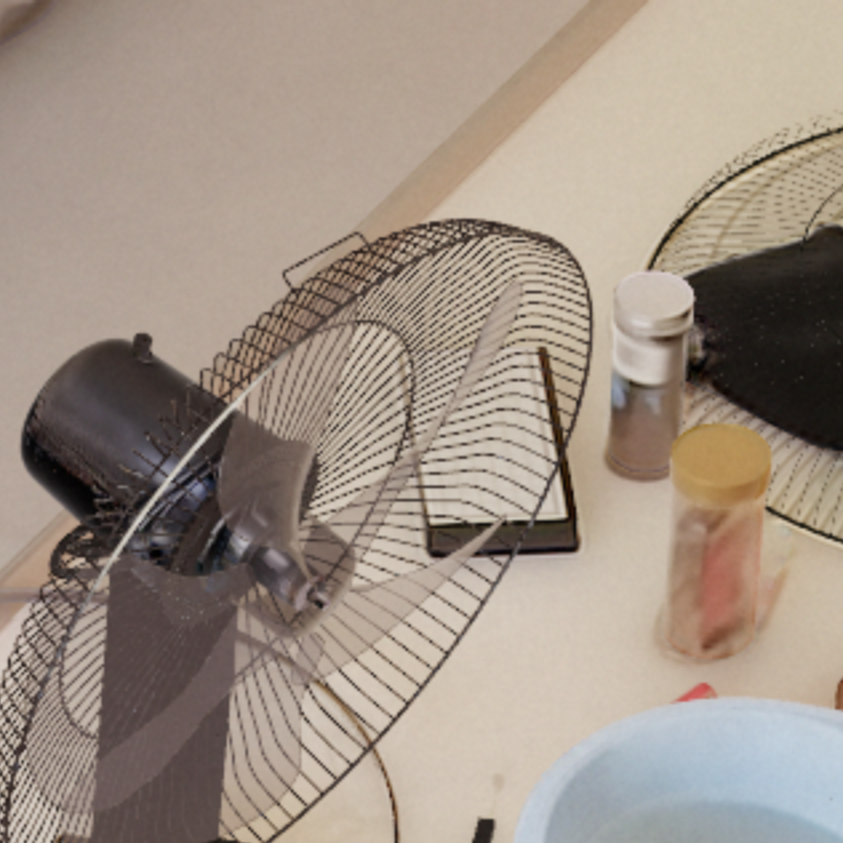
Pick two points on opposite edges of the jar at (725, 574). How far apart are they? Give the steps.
True span ≈ 6.1 cm
Endpoints: (667, 570), (759, 577)
Span in pixels = sqrt((759 - 667)^2 + (577 - 570)^2) = 92 px
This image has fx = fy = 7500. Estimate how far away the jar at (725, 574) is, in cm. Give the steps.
Distance from the camera = focal length * true span / span in pixels = 7500 * 6.1 / 92 = 497.3 cm
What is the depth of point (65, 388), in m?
4.390
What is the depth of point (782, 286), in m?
5.248
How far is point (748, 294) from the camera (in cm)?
524.1
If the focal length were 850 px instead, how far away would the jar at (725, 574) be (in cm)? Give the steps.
Distance from the camera = focal length * true span / span in pixels = 850 * 6.1 / 92 = 56.4 cm
